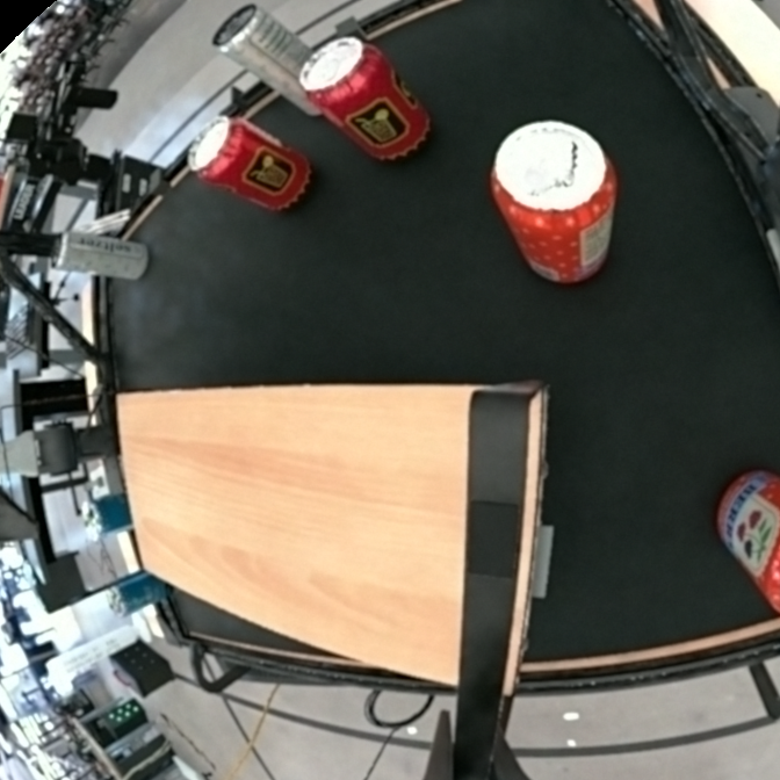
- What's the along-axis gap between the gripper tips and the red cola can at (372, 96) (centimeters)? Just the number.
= 12.7
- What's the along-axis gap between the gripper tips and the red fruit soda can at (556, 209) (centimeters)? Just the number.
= 6.7
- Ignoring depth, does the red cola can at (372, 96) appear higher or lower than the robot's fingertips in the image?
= higher
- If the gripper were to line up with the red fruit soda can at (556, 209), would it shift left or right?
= right
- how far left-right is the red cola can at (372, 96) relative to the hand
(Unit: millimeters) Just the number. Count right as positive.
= -50
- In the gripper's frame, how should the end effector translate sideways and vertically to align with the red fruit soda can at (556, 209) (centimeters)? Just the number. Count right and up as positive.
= [4.9, 19.0]
